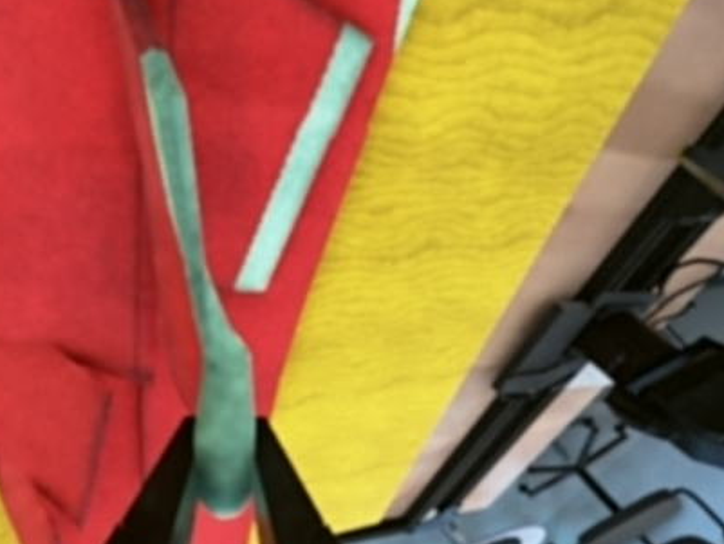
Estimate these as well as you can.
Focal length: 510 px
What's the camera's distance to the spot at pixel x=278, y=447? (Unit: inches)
~4.1 in.

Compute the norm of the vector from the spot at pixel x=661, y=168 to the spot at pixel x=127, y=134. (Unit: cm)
~46.3 cm.

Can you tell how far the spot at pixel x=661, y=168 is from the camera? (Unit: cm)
~49.8 cm.

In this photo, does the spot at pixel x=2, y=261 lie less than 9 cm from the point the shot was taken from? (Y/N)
N.

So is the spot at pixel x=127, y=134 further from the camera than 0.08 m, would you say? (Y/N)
Y.

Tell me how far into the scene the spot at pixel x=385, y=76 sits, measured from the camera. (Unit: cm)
~21.8 cm.

